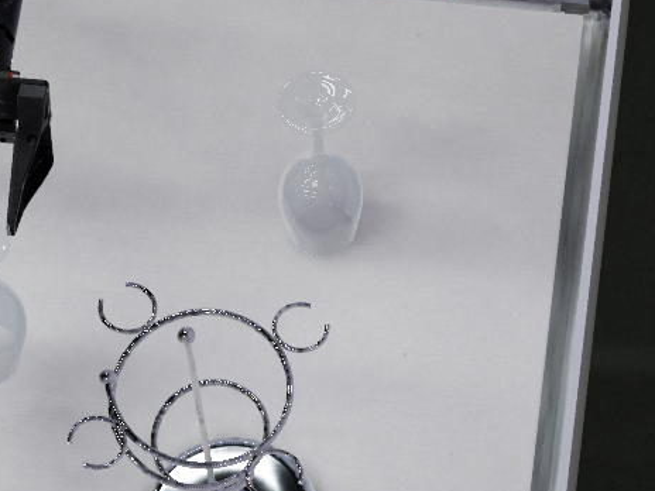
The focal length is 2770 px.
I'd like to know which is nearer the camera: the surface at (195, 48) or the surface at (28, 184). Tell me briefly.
The nearer one is the surface at (28, 184).
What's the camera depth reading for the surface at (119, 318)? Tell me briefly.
2.55m.
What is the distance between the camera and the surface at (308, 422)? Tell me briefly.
Maybe 2.48m.
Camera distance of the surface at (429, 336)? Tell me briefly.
Depth: 2.53m.
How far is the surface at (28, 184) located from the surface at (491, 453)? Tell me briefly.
Looks like 0.49m.
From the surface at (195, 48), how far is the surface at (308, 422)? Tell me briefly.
I get 0.44m.
